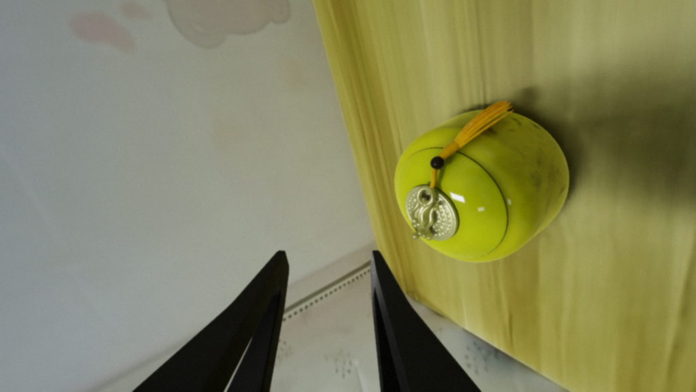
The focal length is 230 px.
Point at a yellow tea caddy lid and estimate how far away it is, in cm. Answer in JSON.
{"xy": [457, 206], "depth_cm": 16.5}
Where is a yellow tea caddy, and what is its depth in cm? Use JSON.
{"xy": [513, 163], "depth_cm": 14.9}
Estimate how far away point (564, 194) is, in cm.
17.2
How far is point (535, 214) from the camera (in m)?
0.153
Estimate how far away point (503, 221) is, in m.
0.155
